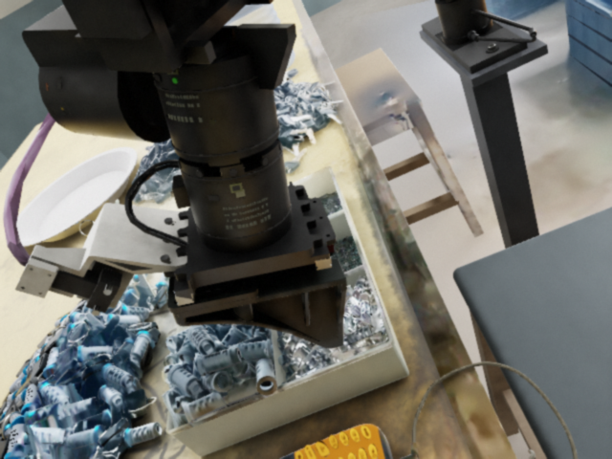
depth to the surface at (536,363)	620 mm.
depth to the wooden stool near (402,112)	1196 mm.
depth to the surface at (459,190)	1430 mm.
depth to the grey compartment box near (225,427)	364 mm.
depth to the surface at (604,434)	532 mm.
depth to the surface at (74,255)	276 mm.
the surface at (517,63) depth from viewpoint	611 mm.
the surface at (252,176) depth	249 mm.
